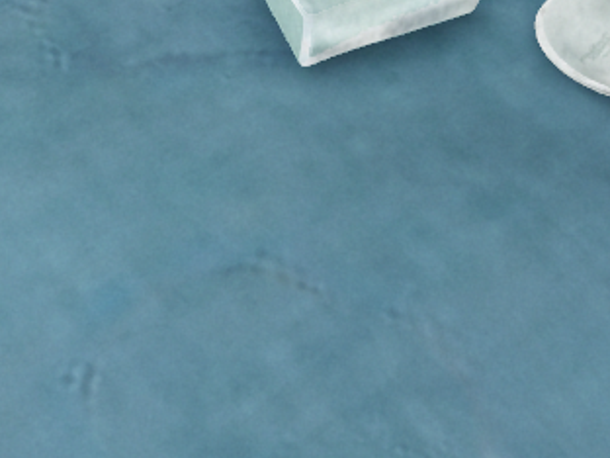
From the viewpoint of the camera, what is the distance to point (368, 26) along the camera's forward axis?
0.992ft

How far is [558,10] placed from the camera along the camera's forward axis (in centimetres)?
30.2

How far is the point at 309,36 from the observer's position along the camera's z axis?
11.48 inches

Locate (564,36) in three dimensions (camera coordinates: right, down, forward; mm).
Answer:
(89, -67, 300)

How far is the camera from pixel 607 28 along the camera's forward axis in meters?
0.28

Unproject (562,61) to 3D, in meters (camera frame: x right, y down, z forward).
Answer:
(0.089, -0.059, 0.304)

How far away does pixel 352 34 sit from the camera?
0.989 feet

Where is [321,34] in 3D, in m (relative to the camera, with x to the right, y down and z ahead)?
(0.006, -0.066, 0.293)

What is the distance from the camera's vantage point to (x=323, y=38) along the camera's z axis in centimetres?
29.5

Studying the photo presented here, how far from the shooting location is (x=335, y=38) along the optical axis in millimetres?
298

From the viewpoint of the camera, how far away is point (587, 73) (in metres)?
0.30

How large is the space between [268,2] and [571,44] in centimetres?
10.7

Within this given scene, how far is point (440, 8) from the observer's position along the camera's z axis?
311 mm
